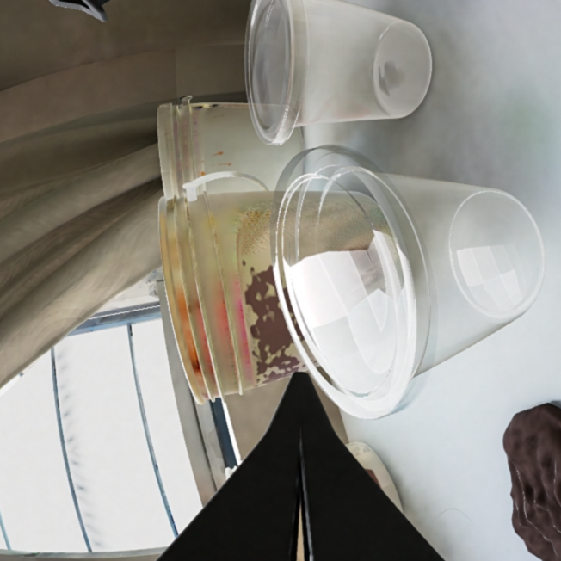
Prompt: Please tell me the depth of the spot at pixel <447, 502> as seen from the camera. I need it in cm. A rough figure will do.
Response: 24

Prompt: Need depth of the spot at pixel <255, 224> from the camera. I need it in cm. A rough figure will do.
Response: 25

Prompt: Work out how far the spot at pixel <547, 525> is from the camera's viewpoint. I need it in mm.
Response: 109

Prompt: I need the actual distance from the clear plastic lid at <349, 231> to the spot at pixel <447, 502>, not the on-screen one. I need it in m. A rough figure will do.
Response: 0.29

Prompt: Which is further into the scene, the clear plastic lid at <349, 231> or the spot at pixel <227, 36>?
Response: spot at pixel <227, 36>

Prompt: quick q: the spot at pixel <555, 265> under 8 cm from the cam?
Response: no

